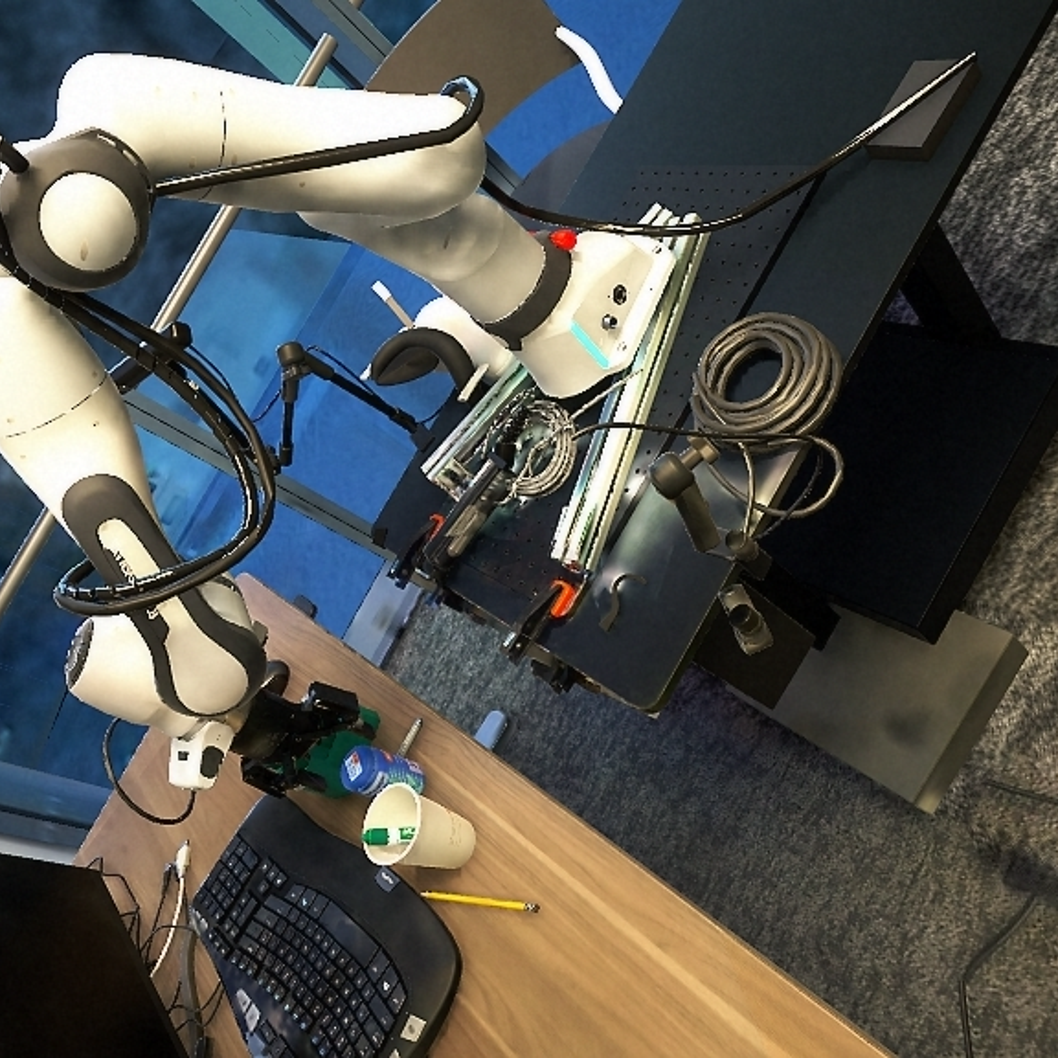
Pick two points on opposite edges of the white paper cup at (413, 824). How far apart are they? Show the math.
True size ≈ 12.5 cm
Endpoints: (365, 822), (473, 828)
Size in pixels = √((473 − 365)² + (828 − 822)²) = 108 px
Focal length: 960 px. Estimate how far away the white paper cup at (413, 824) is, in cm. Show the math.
Distance from the camera = focal length × true size ÷ size in pixels = 960 × 12.5 ÷ 108 = 111.1 cm
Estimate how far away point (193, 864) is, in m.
1.448
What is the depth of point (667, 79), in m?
1.417
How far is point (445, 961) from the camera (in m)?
1.045
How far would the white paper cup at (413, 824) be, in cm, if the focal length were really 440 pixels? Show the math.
Distance from the camera = focal length × true size ÷ size in pixels = 440 × 12.5 ÷ 108 = 50.9 cm
